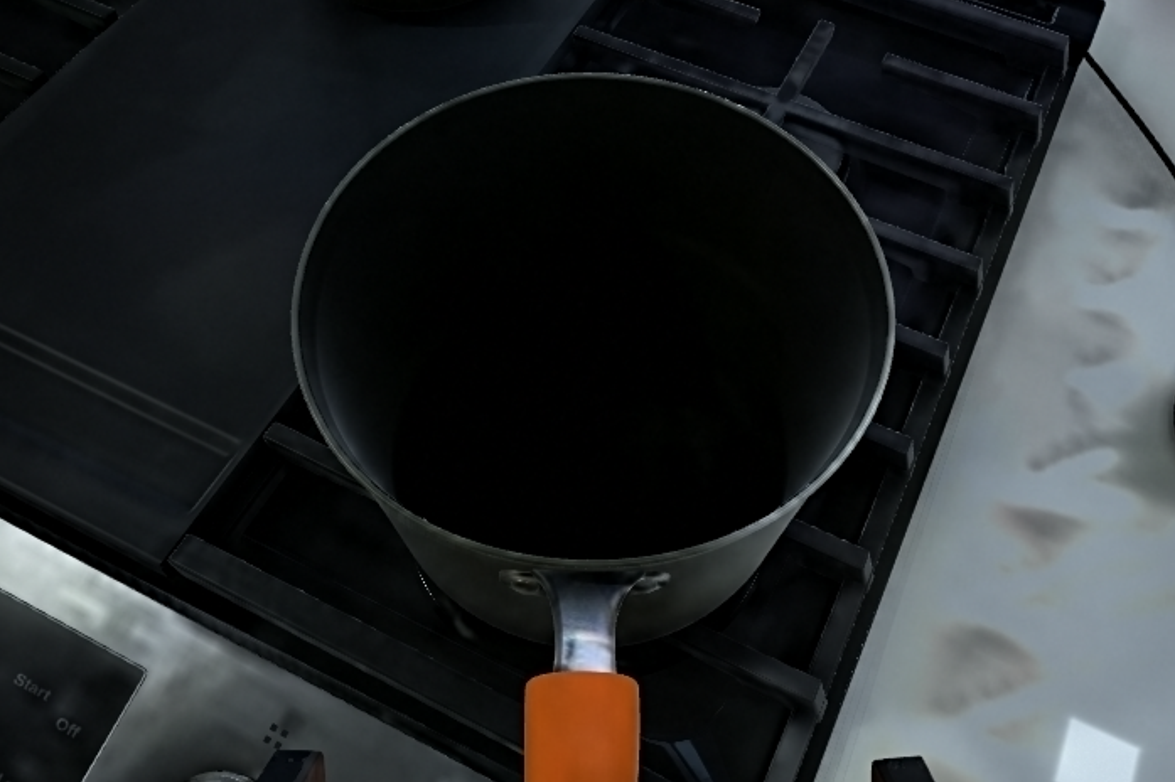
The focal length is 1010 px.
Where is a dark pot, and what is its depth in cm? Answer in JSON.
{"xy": [553, 371], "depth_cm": 45.7}
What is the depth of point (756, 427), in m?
0.440
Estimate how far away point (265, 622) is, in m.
0.424
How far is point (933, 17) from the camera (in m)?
0.604
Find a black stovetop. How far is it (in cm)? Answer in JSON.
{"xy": [917, 255], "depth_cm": 50.8}
